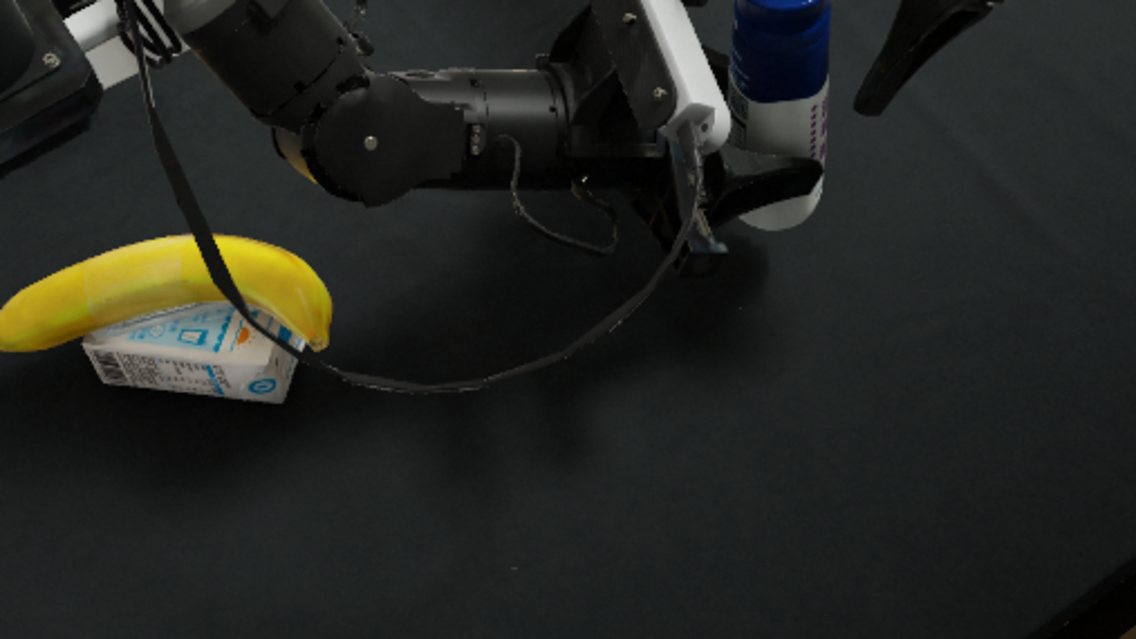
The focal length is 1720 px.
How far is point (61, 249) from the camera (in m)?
1.012
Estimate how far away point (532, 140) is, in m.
0.787
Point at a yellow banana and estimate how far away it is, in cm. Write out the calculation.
Location: (57, 319)
Edges: (89, 259), (106, 326)
Size in the image = √((106 − 89)² + (326 − 259)²) = 69 px
Physical size ≈ 3.7 cm
Depth = focal length × physical size / size in the image = 1720 × 3.7 / 69 = 92.2 cm
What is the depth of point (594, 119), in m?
0.788
